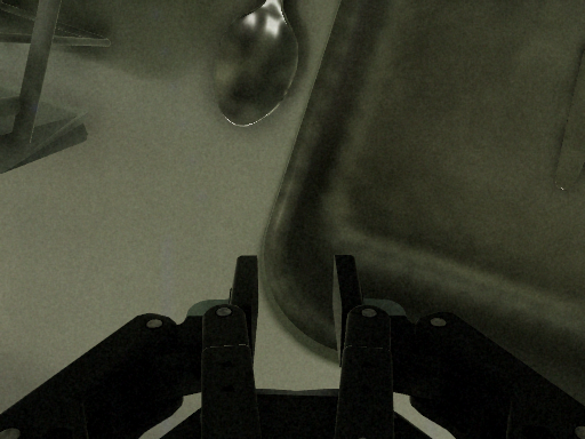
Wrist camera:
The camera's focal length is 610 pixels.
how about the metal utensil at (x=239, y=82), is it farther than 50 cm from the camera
no
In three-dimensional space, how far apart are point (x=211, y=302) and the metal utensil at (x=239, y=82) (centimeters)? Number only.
12.6
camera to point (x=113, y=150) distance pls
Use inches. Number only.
11.7
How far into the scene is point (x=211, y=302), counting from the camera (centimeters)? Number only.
18.7
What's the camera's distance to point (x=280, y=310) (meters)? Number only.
0.322
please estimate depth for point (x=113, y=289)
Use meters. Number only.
0.318
